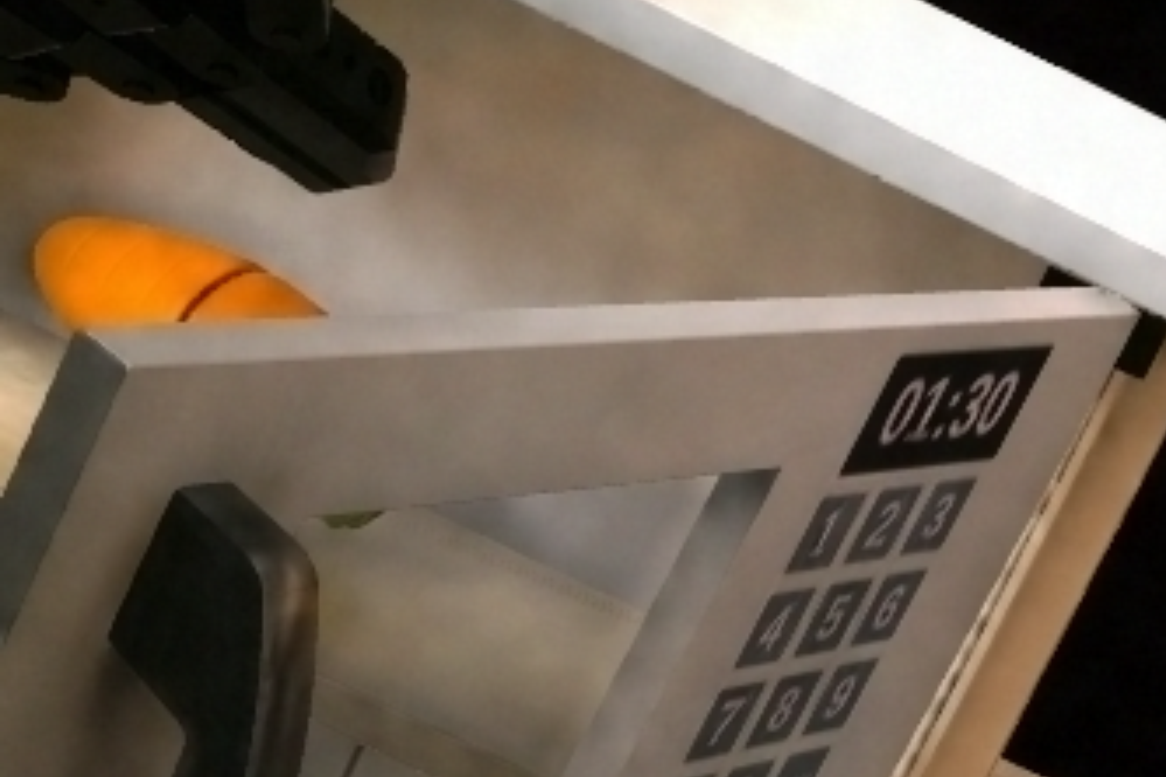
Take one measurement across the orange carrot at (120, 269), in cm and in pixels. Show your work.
Real size ≈ 4.2 cm
Edges: (38, 280), (239, 255)
Size in the image = √((239 − 38)² + (280 − 255)²) = 203 px
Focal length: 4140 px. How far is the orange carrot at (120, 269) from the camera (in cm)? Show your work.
Distance from the camera = focal length × real size ÷ size in the image = 4140 × 4.2 ÷ 203 = 85.7 cm
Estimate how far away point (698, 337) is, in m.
0.595
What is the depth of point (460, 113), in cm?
82.1
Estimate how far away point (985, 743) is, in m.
0.757
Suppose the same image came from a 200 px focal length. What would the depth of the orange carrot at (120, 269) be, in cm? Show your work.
Distance from the camera = focal length × real size ÷ size in the image = 200 × 4.2 ÷ 203 = 4.1 cm
